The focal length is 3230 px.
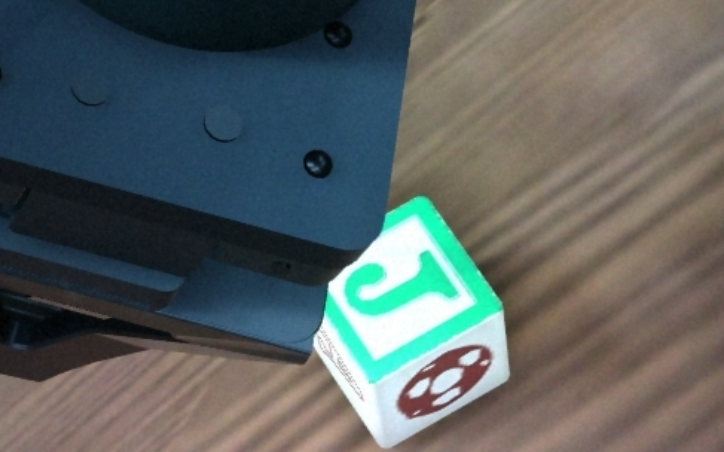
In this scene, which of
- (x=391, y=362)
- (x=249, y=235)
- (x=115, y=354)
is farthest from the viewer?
(x=391, y=362)

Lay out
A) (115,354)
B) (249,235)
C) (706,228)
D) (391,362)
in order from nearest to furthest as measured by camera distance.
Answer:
(249,235) → (115,354) → (391,362) → (706,228)

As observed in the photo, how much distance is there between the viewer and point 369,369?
0.601 metres

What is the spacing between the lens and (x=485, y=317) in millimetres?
604

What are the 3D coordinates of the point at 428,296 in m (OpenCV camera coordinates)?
(0.013, 0.013, 0.608)

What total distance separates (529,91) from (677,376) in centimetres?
7.1

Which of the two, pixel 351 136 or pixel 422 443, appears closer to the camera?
pixel 351 136

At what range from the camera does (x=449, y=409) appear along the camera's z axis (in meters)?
0.626

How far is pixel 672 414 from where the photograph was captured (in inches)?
24.59

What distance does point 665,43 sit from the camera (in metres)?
0.664

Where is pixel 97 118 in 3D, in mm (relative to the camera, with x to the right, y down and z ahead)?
(-34, -14, 414)

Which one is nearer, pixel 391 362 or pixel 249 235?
pixel 249 235

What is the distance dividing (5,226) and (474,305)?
189 millimetres

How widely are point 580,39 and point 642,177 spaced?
35 mm

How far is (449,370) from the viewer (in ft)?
2.009

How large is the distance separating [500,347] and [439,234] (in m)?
0.025

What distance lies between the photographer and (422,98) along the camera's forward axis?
66.3 cm

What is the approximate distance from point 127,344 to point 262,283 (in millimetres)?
44

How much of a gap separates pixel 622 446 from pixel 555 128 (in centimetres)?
7.2

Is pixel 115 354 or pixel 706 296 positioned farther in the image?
pixel 706 296

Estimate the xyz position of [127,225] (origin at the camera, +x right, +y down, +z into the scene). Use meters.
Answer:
(-0.031, 0.000, 0.420)

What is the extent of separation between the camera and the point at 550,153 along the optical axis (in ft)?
2.147

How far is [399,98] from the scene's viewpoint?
430 millimetres
